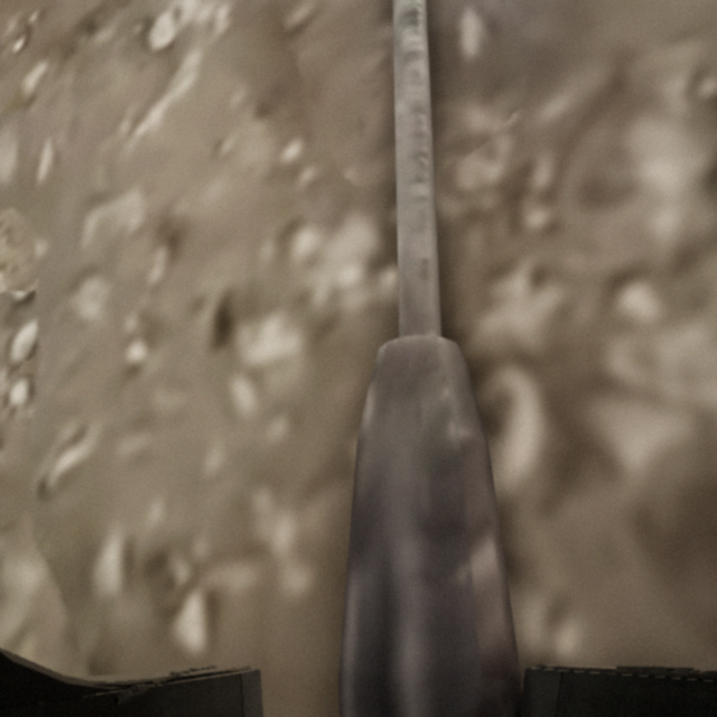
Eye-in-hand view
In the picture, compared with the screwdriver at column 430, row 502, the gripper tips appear lower.
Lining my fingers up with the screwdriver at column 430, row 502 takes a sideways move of 0.7 cm to the right.
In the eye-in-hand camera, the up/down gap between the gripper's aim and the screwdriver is 1.8 cm up.
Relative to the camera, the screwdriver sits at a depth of 10.5 cm.
